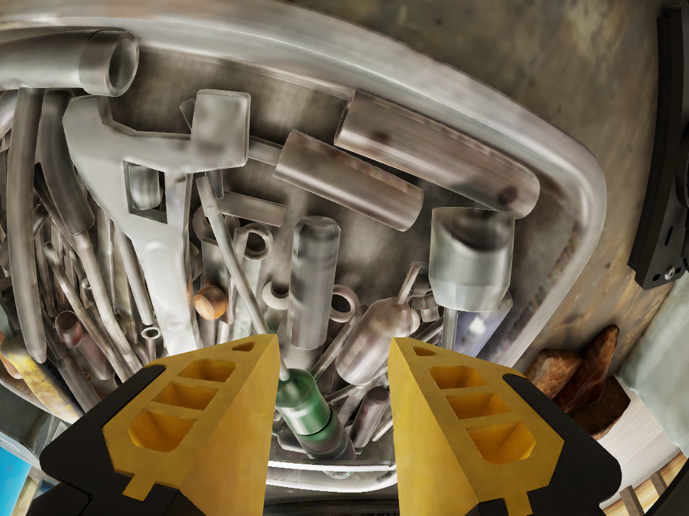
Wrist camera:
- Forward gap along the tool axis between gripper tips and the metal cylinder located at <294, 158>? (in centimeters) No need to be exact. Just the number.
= 5
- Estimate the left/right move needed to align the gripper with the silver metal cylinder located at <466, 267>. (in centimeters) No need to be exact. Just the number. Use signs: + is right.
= 5
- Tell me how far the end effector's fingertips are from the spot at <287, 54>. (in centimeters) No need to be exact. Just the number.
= 9
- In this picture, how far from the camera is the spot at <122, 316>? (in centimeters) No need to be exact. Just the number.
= 16
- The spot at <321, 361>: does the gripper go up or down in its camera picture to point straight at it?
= down
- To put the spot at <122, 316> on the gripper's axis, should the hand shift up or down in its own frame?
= down
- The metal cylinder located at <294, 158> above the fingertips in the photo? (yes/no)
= yes
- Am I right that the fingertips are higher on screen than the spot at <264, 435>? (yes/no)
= yes
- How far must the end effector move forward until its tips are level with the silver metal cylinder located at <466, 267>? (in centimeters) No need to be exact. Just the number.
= 3
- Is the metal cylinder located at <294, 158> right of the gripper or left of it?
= left
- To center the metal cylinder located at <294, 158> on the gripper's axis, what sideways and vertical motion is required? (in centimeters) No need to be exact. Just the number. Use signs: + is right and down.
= -1, -4
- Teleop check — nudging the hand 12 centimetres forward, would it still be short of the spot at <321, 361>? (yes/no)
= no
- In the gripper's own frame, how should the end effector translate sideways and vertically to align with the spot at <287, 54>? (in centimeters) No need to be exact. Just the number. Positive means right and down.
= -1, -8
